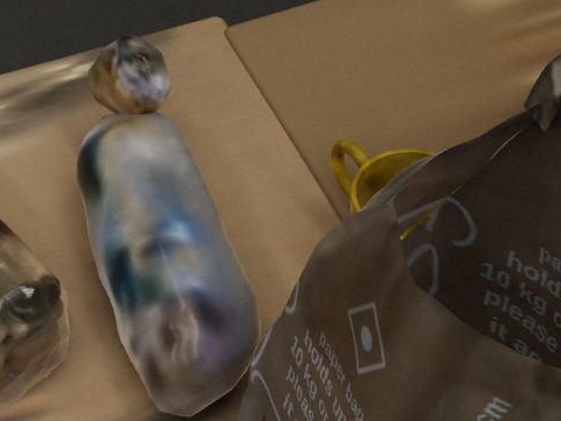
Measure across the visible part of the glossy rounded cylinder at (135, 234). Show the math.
Physical size ~ 9.9 cm
Edges: (92, 251), (214, 204)
Size in pixels = sqrt((214 - 92)**2 + (251 - 204)**2) = 131 px
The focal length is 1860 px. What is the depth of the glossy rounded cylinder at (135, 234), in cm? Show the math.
Distance = focal length * physical size / size in pixels = 1860 * 9.9 / 131 = 140.6 cm
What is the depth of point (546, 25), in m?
1.59
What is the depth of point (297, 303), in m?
1.15
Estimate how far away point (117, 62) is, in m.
1.45
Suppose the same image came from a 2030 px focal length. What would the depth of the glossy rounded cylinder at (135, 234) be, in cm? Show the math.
Distance = focal length * physical size / size in pixels = 2030 * 9.9 / 131 = 153.4 cm
